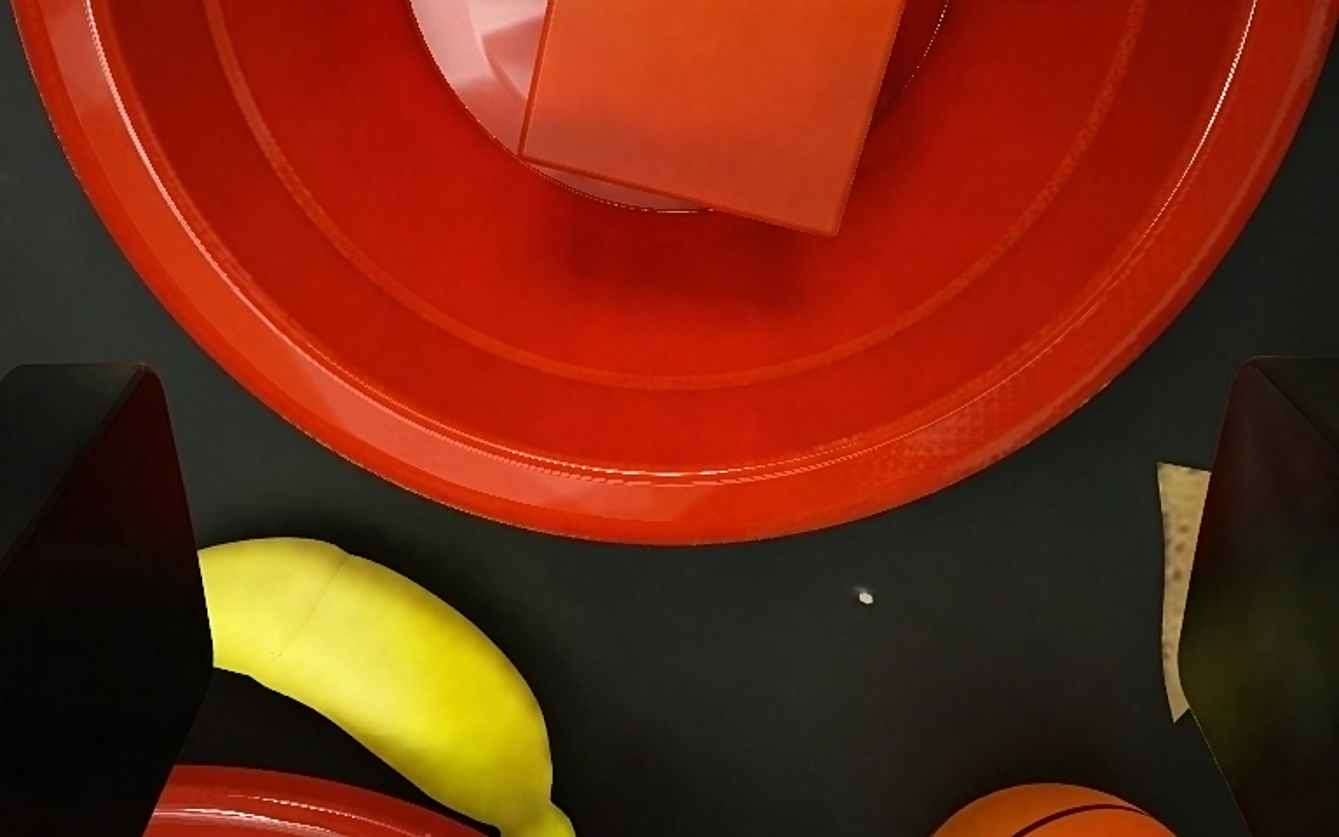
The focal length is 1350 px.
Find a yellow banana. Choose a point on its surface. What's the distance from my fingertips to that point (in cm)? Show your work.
Where the fingertips would meet: at (698, 494), depth ≈ 7.9 cm
Yellow banana: at (407, 675), depth ≈ 24.0 cm
Forward = object depth - fingertip depth = 24.0 - 7.9 = 16.1 cm
Right of the fingertips ≈ -4.8 cm
Down from the fingertips ≈ 4.1 cm
Total distance = √(forward² + right² + down²) = √(16.1² + (-4.8)² + 4.1²) = 17.3 cm
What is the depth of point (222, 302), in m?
0.189
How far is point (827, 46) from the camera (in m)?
0.179
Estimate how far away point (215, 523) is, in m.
0.260
